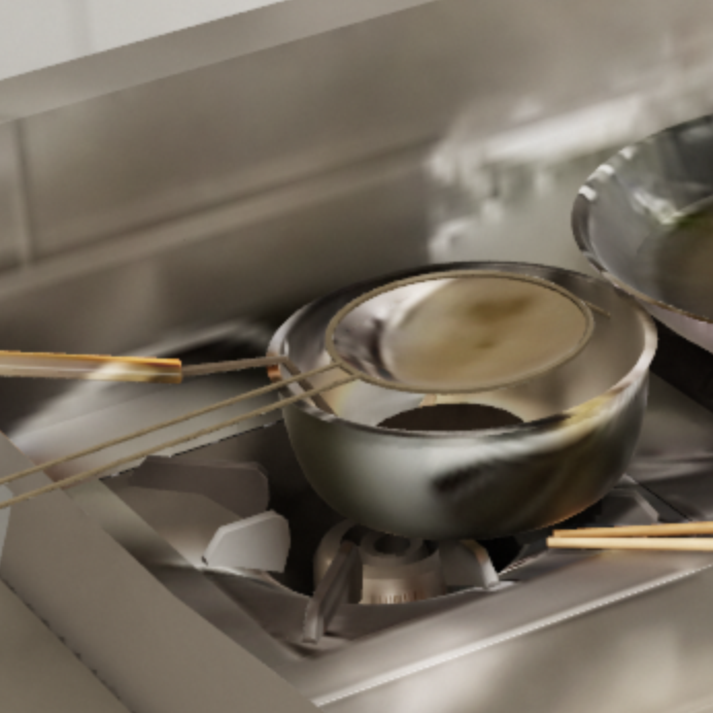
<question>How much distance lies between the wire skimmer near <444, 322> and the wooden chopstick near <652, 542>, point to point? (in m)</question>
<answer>0.24</answer>
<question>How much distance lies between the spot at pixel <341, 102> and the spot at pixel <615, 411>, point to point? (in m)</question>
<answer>0.39</answer>
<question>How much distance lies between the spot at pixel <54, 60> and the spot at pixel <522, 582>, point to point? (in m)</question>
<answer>0.54</answer>
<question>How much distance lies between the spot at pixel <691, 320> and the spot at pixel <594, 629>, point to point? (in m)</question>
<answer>0.24</answer>
